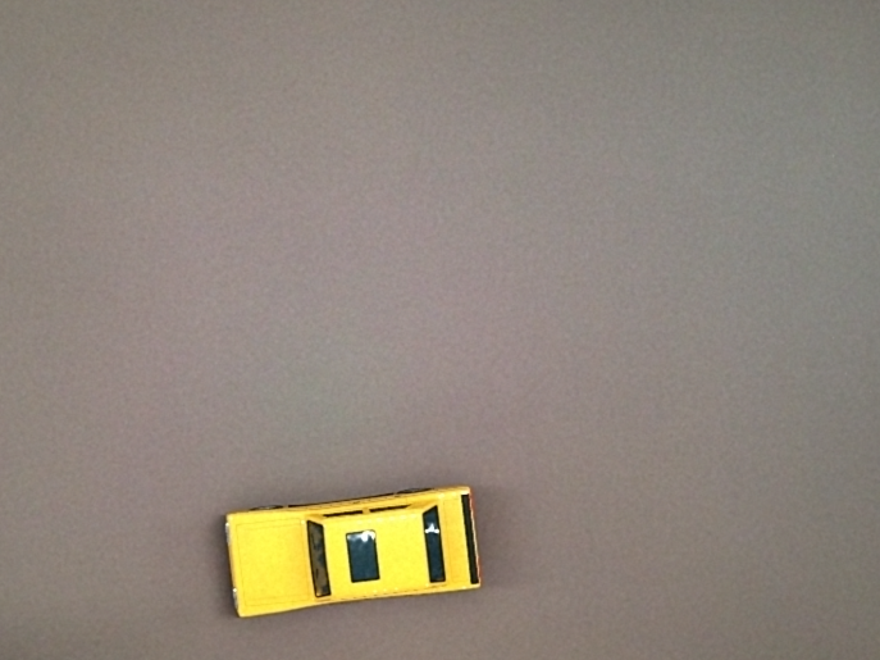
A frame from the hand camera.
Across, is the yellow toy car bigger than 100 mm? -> No.
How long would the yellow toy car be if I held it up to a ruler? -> Around 107 mm.
